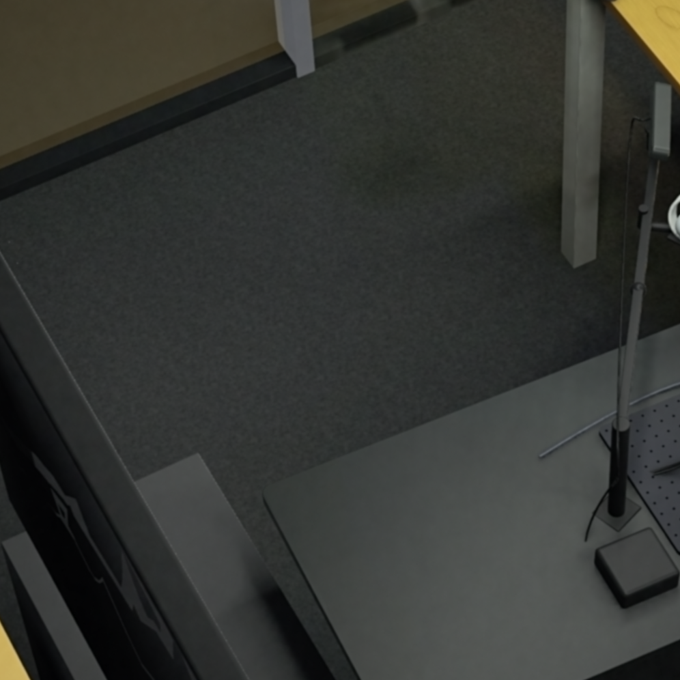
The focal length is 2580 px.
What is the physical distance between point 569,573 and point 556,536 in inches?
3.21

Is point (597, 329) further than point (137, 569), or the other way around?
point (597, 329)

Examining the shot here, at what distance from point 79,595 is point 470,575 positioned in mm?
780

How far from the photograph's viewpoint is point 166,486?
16.404 ft

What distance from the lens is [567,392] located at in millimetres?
4817

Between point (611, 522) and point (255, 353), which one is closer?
point (611, 522)

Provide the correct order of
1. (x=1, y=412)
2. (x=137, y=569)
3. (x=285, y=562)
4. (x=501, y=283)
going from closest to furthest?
(x=137, y=569) → (x=1, y=412) → (x=285, y=562) → (x=501, y=283)

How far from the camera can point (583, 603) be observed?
14.900 ft

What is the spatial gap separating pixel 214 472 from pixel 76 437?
89.33 inches

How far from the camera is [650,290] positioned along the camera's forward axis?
6.115 m

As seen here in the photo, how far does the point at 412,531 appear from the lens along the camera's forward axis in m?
4.638

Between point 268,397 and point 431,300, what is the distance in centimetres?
46.9

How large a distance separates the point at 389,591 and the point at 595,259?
181.5 cm

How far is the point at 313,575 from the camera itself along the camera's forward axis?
15.046 feet

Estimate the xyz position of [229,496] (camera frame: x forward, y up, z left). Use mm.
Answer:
(5823, -351, 248)

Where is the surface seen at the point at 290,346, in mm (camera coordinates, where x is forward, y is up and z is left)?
(6071, -15, 116)

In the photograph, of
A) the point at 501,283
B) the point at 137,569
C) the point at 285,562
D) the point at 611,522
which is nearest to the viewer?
the point at 137,569

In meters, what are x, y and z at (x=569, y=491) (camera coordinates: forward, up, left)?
(4.685, -0.274, -0.415)

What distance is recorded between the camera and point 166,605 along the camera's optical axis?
3.430 metres

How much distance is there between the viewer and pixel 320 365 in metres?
6.032

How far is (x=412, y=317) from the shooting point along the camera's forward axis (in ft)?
20.024

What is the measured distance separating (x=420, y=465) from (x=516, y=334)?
137.9 centimetres

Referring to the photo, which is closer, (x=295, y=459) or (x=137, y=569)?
(x=137, y=569)
